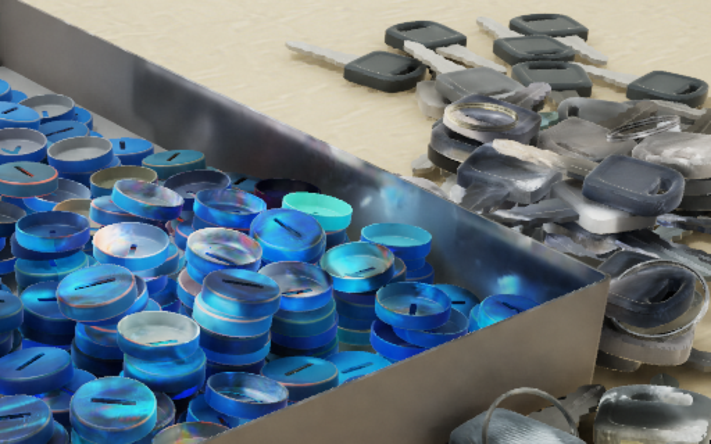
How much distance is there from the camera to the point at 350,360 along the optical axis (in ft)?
1.359

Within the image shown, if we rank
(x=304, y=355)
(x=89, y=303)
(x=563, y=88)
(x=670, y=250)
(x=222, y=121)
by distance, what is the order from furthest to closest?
1. (x=563, y=88)
2. (x=222, y=121)
3. (x=670, y=250)
4. (x=304, y=355)
5. (x=89, y=303)

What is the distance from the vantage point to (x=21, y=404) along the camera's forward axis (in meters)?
0.371

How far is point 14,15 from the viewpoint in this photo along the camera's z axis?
581 millimetres

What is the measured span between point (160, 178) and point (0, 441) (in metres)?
0.146

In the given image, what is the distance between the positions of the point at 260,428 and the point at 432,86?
0.265m

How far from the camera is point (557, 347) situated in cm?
41.0

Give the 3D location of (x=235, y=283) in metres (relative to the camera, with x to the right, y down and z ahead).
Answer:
(-0.028, 0.014, 0.410)

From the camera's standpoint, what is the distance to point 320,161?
0.484 meters

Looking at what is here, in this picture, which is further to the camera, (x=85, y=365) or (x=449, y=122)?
(x=449, y=122)

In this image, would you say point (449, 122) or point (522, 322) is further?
point (449, 122)

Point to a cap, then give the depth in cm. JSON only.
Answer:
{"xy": [139, 326], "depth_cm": 39.5}

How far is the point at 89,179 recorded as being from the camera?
1.590 feet

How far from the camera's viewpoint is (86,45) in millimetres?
554

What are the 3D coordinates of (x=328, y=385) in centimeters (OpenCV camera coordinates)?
(-0.6, 3.6, 39.6)

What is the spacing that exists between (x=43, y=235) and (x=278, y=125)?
8.4cm

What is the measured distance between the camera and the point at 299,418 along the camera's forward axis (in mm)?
355
